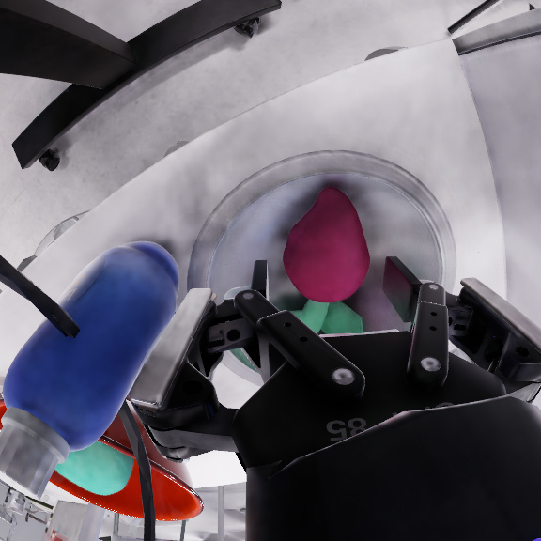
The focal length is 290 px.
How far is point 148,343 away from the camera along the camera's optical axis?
4.23 inches

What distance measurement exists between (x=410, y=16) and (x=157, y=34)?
496 mm

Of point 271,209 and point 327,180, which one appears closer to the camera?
point 327,180

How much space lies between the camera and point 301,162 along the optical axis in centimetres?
13.1

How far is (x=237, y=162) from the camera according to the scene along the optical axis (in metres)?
0.132

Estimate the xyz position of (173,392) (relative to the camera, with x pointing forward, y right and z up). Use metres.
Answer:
(0.071, -0.026, -0.032)

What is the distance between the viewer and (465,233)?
14.9 centimetres

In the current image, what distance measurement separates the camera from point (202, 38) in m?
0.373

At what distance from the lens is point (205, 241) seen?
148mm

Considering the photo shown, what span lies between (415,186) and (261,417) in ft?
0.430

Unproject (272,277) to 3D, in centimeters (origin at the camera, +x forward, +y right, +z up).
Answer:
(22.3, 0.2, -0.5)

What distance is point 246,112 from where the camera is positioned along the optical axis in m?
0.122

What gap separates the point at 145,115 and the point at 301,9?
37.0 cm

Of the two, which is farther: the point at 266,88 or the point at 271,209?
the point at 266,88

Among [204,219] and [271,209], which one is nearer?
[204,219]

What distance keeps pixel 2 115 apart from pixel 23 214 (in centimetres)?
27.5

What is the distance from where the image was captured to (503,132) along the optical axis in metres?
0.107

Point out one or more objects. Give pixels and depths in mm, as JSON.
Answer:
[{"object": "pink radish plushie", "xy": [329, 256], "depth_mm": 167}]
